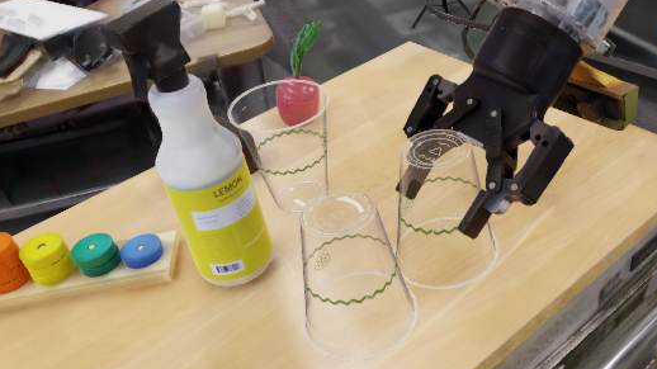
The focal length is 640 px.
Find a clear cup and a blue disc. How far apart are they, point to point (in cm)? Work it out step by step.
Clear cup: at (436, 192), depth ≈ 48.0 cm
Blue disc: at (151, 249), depth ≈ 58.2 cm
Difference across the image ≈ 25.6 cm
Depth difference = 58.2 − 48.0 = 10.2 cm
Straight-line distance = √(difference across the image² + depth difference²) = √(25.6² + 10.2²) = 27.6 cm
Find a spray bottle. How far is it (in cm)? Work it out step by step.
Location: (227, 206)
Edges: (167, 193), (248, 167)
Apparent size = √((248 − 167)² + (193 − 167)²) = 85 px
True size ≈ 6.6 cm
Depth = focal length × true size ÷ apparent size = 640 × 6.6 ÷ 85 = 49.7 cm
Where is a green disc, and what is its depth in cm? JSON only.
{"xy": [110, 265], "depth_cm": 57.8}
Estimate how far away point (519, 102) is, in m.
0.493
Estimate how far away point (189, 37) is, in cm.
148.5
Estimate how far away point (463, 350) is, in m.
0.479
